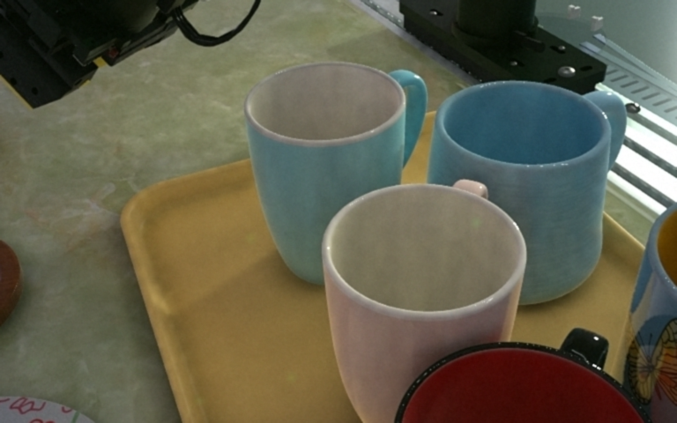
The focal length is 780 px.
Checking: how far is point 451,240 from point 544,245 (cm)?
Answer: 7.0 centimetres
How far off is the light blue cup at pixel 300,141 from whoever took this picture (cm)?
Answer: 36.6 centimetres
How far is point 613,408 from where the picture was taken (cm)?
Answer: 27.5 centimetres
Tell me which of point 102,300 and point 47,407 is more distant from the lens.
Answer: point 102,300
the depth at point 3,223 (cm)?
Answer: 50.1 centimetres
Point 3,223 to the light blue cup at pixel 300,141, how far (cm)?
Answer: 24.3 centimetres
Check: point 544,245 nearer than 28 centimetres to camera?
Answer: no
